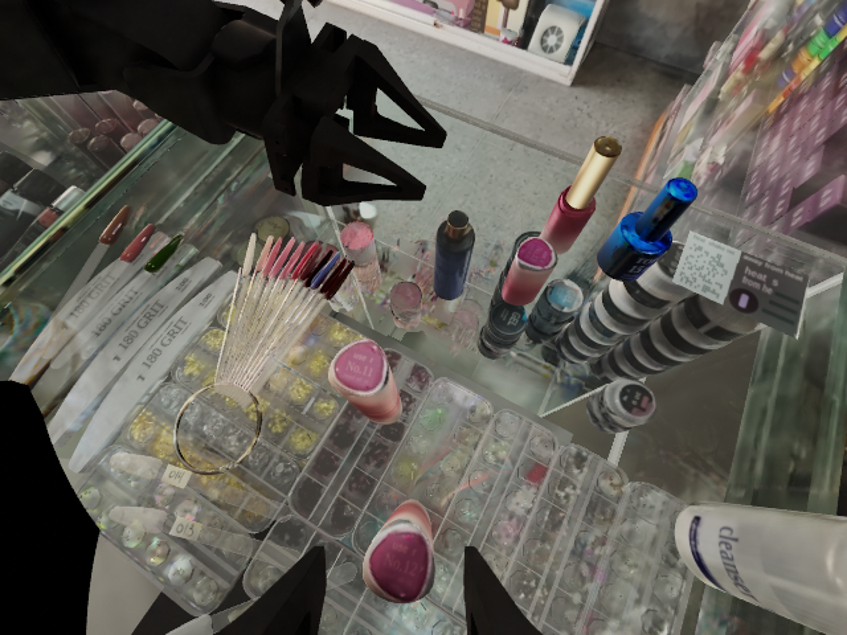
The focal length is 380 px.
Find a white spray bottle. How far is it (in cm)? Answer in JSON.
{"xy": [790, 556], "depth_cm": 14.9}
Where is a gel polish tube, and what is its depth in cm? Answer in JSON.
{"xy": [564, 232], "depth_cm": 25.9}
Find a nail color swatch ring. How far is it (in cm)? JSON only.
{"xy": [256, 356], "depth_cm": 24.9}
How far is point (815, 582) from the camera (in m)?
0.138
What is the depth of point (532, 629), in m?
0.070
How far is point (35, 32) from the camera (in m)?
0.216
